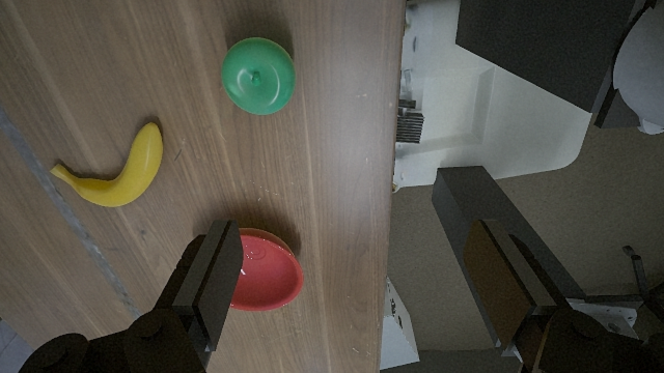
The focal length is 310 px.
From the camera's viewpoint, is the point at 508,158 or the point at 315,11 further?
the point at 508,158

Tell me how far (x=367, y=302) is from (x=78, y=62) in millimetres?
534

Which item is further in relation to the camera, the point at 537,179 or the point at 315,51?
the point at 537,179

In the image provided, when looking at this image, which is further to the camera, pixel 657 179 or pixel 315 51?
pixel 657 179

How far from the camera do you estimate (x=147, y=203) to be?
444 millimetres

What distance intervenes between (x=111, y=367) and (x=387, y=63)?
0.337 metres

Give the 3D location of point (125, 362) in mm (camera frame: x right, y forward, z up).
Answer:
(-48, 72, -41)

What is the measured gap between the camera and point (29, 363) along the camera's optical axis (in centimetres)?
6.7

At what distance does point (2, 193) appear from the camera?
0.437 m

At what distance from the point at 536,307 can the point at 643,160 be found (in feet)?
6.012

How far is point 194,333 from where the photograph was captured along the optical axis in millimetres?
81

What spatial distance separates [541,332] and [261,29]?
33.7 centimetres

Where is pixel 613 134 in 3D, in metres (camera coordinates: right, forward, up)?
(1.170, 1.291, 0.218)

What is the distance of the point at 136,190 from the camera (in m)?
0.392

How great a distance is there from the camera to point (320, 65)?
0.339 metres

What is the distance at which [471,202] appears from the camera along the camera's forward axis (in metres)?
0.820

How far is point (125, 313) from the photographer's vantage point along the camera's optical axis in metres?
0.588

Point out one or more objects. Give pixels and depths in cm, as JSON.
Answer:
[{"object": "green apple", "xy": [270, 81], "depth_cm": 28.1}, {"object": "yellow banana", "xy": [103, 195], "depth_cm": 39.6}]
